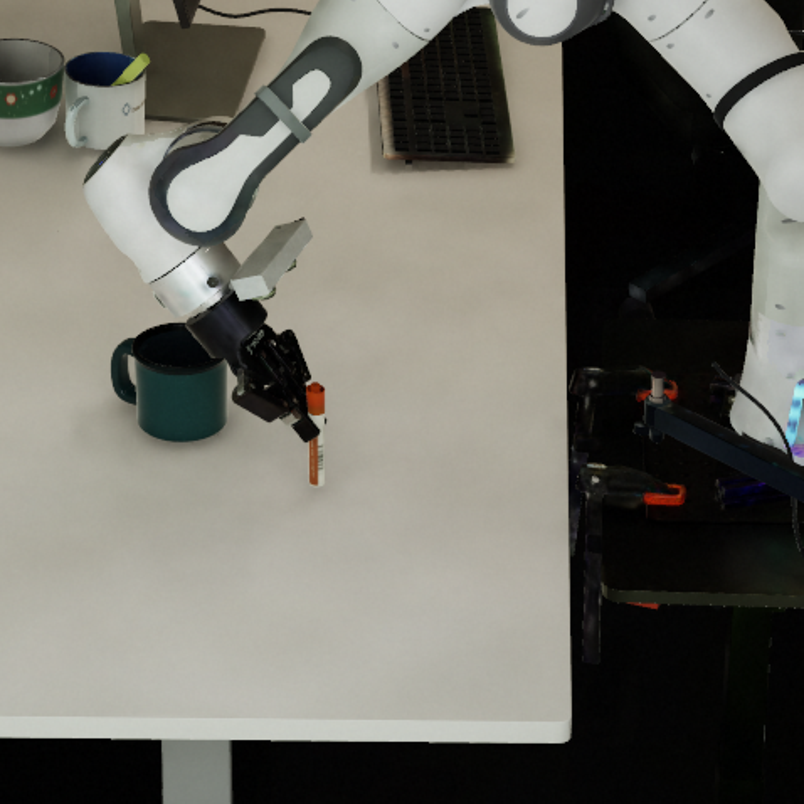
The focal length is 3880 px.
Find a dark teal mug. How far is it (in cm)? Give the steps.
Location: (179, 412)
Opposite edges: (169, 322), (169, 440)
Apparent span = 440 − 322 = 118 px
Physical span ≈ 13.3 cm
Distance from the camera = focal length × physical span ÷ apparent span = 3880 × 13.3 ÷ 118 = 437.3 cm
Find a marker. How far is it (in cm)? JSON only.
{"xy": [317, 465], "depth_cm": 405.2}
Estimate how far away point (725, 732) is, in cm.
424.3
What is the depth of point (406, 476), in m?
4.110
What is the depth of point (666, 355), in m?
4.298
